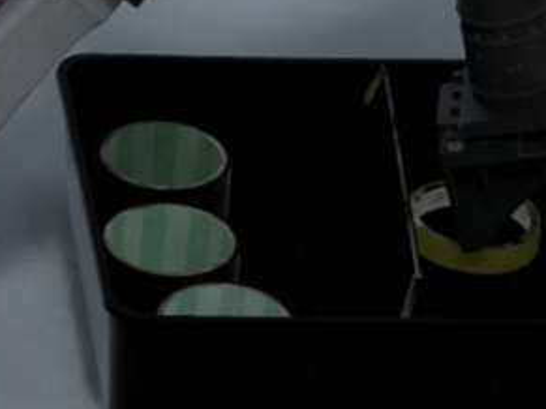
Operator: Depth to the surface at (149, 286), please. (Unit: feet) A rough figure will do. Format: JSON
Robot: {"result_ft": 7}
Operator: Does the surface at (447, 254) fall at a range of less than 11 feet from the camera? Format: JSON
Robot: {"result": true}
Operator: So how far away from us is the surface at (359, 334) in this picture? (Unit: feet) A rough figure will do. Format: JSON
Robot: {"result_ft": 7}
Operator: Checking: how far is the surface at (246, 229) from my camera right now? (Unit: feet) A rough figure will do. Format: JSON
Robot: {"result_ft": 8}
Operator: How far into the scene is the surface at (522, 141), counting from the camera? (Unit: feet) A rough figure will do. Format: JSON
Robot: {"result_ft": 8}
Operator: Checking: how far is the surface at (252, 136) from my camera right now? (Unit: feet) A rough figure will do. Format: JSON
Robot: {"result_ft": 8}
